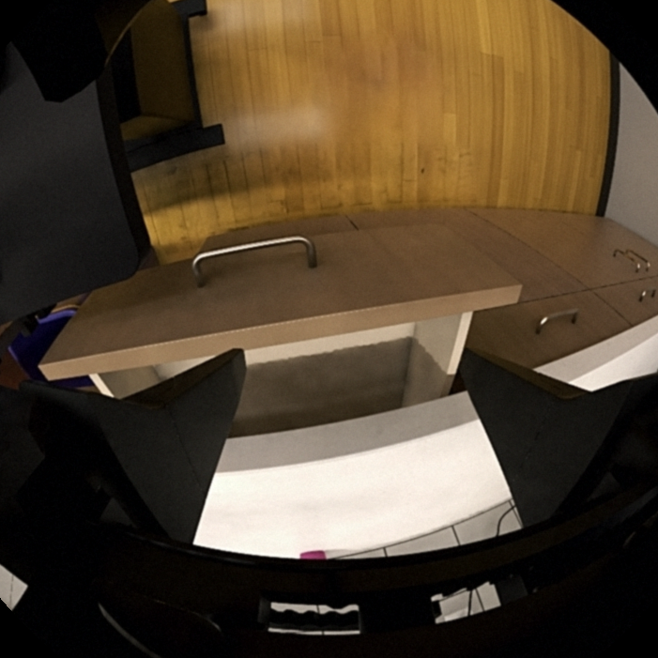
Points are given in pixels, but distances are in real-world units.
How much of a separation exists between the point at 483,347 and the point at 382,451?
0.736 ft

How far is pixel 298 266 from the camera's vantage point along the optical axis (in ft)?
0.841

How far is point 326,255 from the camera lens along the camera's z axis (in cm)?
26.9

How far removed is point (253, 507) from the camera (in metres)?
0.282

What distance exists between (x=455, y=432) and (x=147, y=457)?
0.263 metres

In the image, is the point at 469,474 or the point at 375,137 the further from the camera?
the point at 375,137

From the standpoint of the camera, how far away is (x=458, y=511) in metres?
0.524

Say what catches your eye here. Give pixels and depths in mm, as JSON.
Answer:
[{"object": "cabinet door", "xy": [585, 267], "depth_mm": 548}]

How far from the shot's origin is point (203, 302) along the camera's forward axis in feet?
0.724

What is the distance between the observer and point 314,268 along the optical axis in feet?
0.818

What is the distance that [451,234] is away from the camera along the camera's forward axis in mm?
302

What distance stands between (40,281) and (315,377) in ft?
1.134

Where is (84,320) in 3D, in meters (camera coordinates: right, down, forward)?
(-0.242, -0.008, 0.220)

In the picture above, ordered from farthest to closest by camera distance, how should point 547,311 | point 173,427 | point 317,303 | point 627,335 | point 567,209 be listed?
point 567,209
point 547,311
point 627,335
point 317,303
point 173,427

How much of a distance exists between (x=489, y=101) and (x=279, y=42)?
2.498ft

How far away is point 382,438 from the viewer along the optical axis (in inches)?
9.59

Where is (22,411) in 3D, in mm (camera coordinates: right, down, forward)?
(-49, 14, 28)

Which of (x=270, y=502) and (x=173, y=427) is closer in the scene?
(x=173, y=427)
